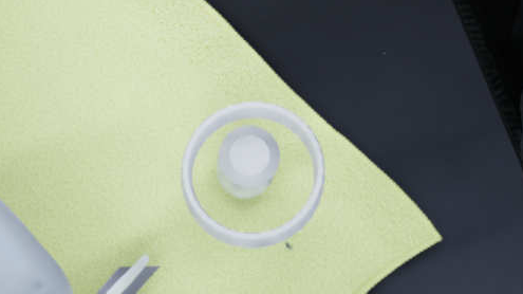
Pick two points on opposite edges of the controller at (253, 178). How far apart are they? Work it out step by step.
True size: about 8.6 cm
Endpoints: (253, 101), (253, 248)
Apparent size = 248 - 101 = 147 px
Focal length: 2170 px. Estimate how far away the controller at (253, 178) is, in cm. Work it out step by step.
Depth = focal length * true size / apparent size = 2170 * 8.6 / 147 = 127.0 cm
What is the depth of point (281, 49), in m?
1.40
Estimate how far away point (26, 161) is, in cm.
136.8
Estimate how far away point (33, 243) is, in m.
1.15
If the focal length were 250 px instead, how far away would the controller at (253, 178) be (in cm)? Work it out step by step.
Depth = focal length * true size / apparent size = 250 * 8.6 / 147 = 14.6 cm
